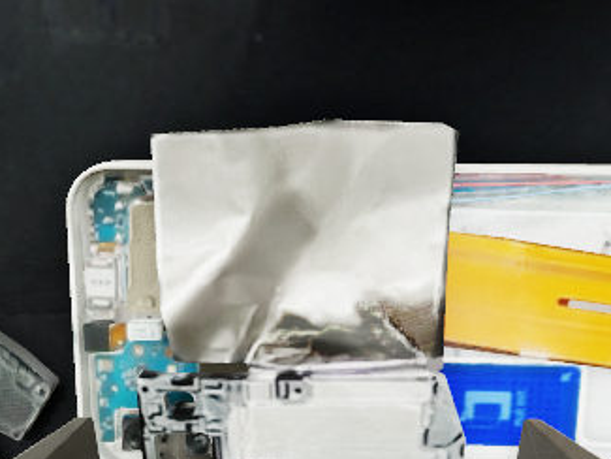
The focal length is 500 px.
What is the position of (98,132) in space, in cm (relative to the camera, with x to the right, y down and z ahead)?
(-4.8, -2.2, 11.4)

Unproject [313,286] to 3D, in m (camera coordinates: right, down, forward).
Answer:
(0.001, 0.011, 0.103)

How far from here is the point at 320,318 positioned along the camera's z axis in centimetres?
10.5

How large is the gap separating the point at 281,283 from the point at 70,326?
5.7 centimetres

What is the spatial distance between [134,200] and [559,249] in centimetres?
9.1

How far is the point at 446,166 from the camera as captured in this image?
0.101 meters

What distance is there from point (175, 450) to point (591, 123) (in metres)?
0.122

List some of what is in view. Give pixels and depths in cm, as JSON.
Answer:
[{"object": "grey board shield", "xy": [354, 407], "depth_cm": 11.1}, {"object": "orange flex cable", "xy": [499, 301], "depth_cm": 11.0}]

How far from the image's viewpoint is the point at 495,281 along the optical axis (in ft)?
0.358

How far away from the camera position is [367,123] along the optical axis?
0.316 ft

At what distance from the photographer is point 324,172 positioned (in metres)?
0.098

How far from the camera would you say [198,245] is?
0.100 m

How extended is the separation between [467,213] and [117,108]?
81 millimetres

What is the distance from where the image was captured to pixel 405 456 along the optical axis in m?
0.116

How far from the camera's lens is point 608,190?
0.360ft
